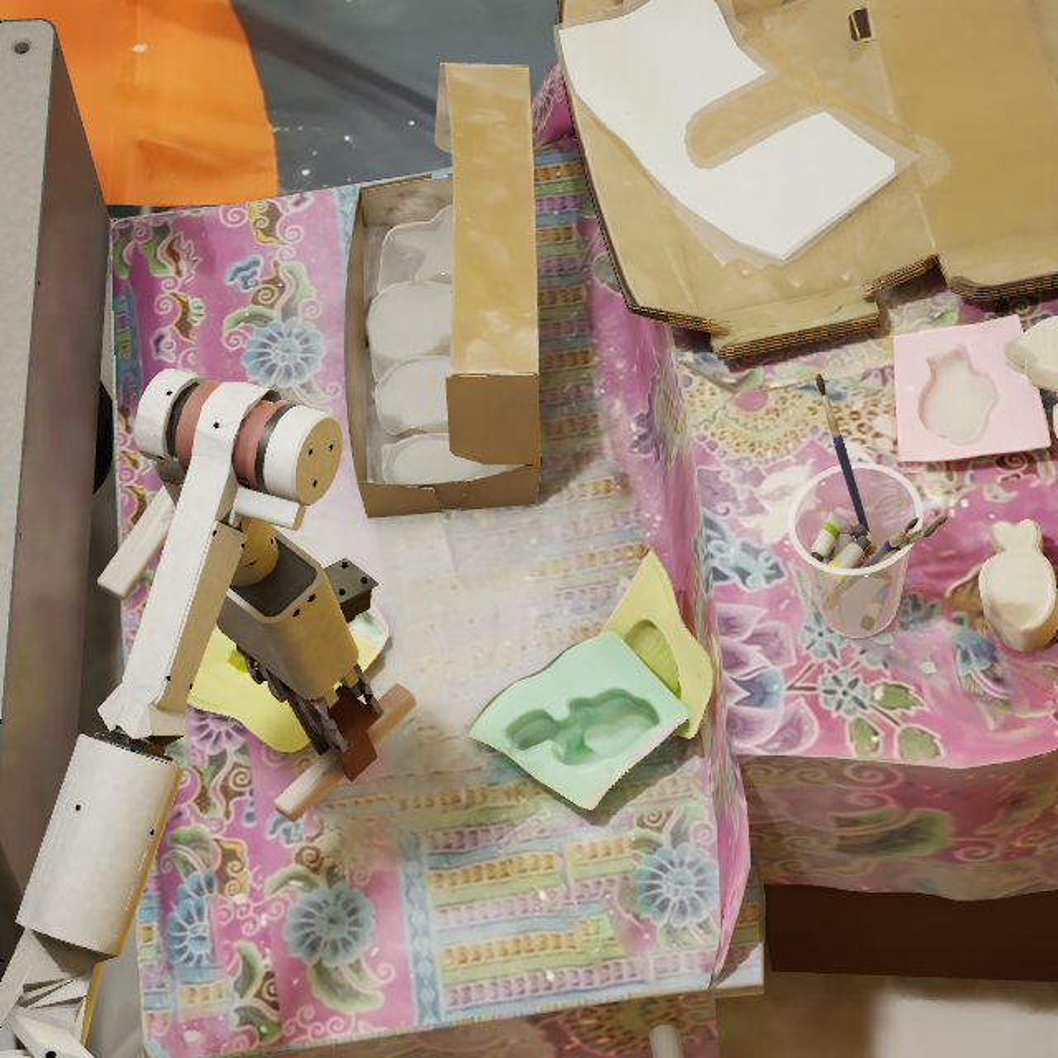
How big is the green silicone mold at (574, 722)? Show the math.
Actual span ≈ 9.2 cm
Edge pixels: (525, 770), (641, 660)
Span in the image = √((641 − 525)² + (770 − 660)²) = 160 px
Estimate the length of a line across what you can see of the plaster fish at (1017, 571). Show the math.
Actual span ≈ 7.3 cm
Edge pixels: (1015, 524), (1021, 652)
Span in the image = √((1021 − 1015)² + (652 − 524)²) = 128 px
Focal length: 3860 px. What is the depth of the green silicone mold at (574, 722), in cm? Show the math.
Depth = focal length × actual span / span in the image = 3860 × 9.2 / 160 = 221.9 cm
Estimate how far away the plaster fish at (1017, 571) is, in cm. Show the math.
Depth = focal length × actual span / span in the image = 3860 × 7.3 / 128 = 220.1 cm
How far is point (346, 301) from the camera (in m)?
2.363
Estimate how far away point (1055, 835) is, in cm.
215.1
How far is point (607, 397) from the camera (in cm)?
236.2
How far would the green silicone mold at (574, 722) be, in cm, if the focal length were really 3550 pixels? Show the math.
Depth = focal length × actual span / span in the image = 3550 × 9.2 / 160 = 204.1 cm
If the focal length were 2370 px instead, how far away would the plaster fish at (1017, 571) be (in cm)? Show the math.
Depth = focal length × actual span / span in the image = 2370 × 7.3 / 128 = 135.2 cm
